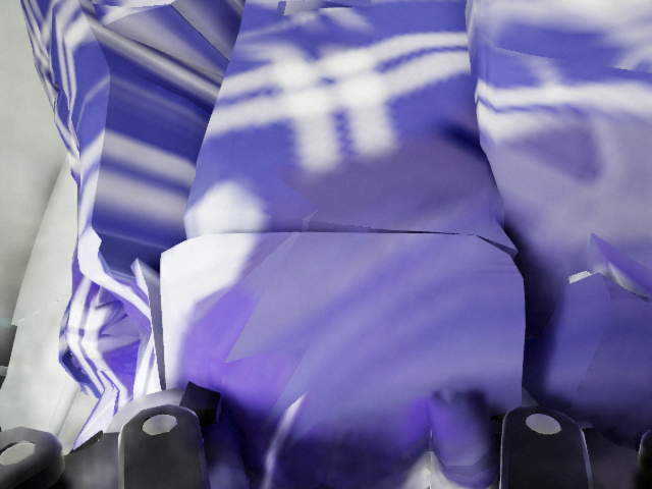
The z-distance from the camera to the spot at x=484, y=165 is 5 in.
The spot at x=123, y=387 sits 7 in from the camera.
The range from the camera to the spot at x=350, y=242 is 4 in.
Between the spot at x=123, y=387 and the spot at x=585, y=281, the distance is 5 in.
